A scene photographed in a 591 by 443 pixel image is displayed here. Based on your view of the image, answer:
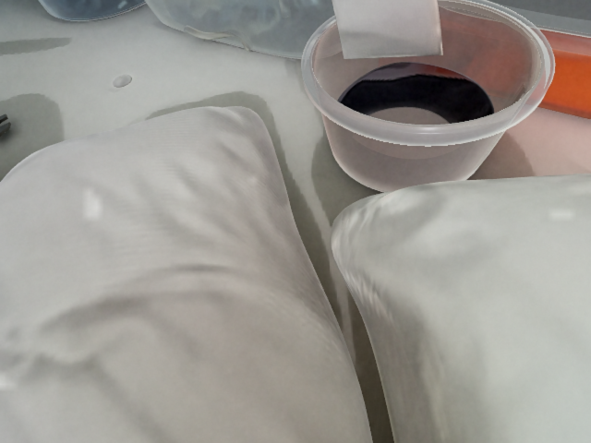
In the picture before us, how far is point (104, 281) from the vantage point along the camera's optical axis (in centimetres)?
6.9

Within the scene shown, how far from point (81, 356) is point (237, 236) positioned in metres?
0.038

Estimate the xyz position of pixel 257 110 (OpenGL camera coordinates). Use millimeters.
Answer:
(-22, 63, -210)

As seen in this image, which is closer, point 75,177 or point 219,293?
point 219,293

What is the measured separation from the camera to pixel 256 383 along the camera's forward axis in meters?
0.063

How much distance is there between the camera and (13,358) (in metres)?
0.061

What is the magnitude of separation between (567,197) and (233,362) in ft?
0.229

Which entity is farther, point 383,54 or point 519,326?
point 383,54

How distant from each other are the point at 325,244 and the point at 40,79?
0.785 feet

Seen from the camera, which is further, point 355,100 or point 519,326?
point 355,100

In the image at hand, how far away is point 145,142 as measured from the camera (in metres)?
0.105

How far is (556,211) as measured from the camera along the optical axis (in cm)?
6.9

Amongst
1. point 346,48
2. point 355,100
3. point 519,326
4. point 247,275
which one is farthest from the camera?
point 355,100

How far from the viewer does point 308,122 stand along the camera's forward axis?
20.0 cm

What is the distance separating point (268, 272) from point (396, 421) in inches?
1.60

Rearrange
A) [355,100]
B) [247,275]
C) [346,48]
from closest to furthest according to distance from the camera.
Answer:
[247,275] → [346,48] → [355,100]

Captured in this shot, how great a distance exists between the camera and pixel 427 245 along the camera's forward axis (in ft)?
0.235

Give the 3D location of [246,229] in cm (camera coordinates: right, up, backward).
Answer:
(-1.2, -0.2, -8.9)

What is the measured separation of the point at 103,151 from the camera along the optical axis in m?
0.101

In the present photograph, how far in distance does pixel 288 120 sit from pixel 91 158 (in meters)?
0.122

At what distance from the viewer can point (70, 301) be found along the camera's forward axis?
2.62 inches

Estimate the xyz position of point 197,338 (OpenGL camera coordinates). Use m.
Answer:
(-0.017, -0.020, -0.064)

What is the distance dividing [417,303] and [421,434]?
2.3 cm
